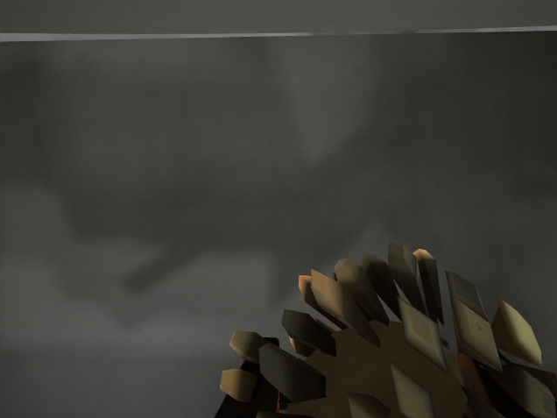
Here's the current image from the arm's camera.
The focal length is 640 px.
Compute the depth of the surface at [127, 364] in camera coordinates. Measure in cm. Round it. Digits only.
19
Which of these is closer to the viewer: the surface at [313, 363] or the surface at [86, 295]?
surface at [313, 363]
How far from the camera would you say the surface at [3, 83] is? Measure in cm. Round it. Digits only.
18
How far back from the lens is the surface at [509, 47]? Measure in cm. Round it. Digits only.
16
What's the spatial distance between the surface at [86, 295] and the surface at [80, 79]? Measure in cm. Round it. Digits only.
6
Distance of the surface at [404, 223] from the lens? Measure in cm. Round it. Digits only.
17
